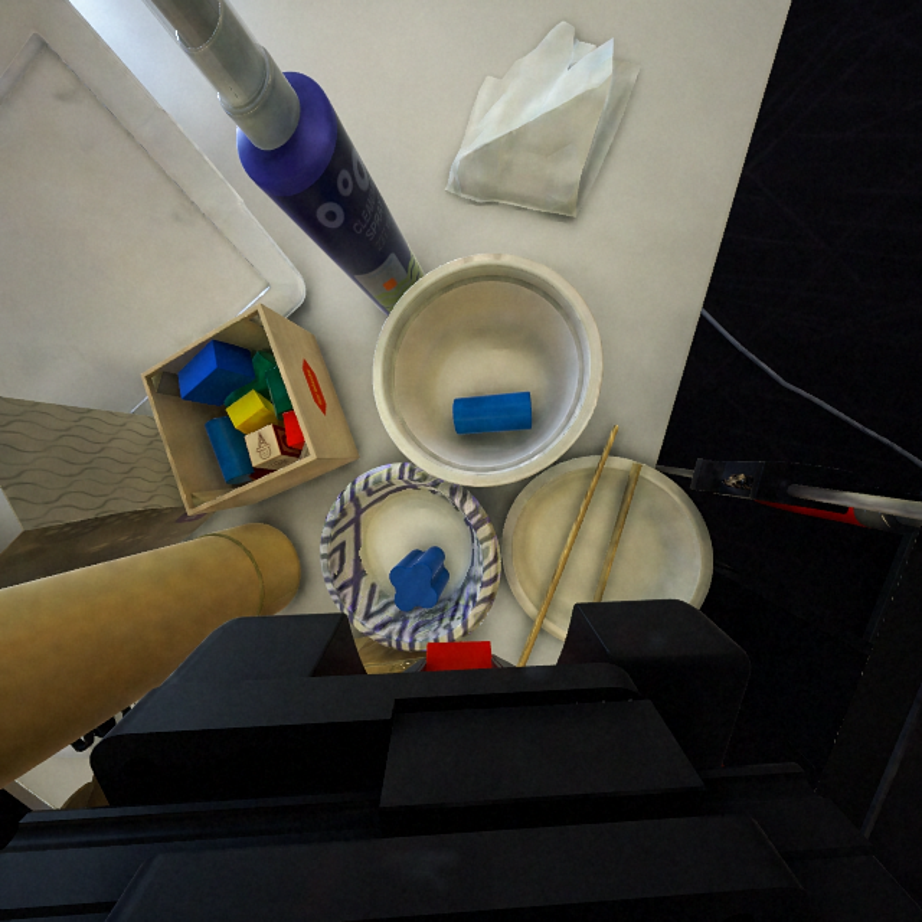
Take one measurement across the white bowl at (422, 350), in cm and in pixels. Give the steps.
Real size ≈ 15.4 cm
Edges: (488, 253), (488, 486)
Size in pixels = 486 - 253 = 233 px
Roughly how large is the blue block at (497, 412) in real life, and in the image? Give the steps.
Real size ≈ 5.9 cm
Edges: (452, 416), (531, 410)
Size in pixels = √((531 - 452)² + (416 - 410)²) = 79 px
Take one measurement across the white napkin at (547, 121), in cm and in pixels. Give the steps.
Real size ≈ 12.3 cm
Edges: (477, 95), (610, 144)
Size in pixels = √((610 - 477)² + (144 - 95)²) = 142 px
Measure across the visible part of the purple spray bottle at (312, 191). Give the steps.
Real size ≈ 4.7 cm
Edges: (288, 216), (355, 149)
Size in pixels = √((355 - 288)² + (216 - 149)²) = 95 px
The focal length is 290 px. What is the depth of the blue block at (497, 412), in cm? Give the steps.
Distance from the camera = focal length × real size / size in pixels = 290 × 5.9 / 79 = 21.7 cm
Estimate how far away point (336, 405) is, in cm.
27.0
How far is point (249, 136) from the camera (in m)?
0.122
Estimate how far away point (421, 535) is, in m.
0.263
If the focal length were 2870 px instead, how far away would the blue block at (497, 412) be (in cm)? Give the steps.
Distance from the camera = focal length × real size / size in pixels = 2870 × 5.9 / 79 = 214.3 cm
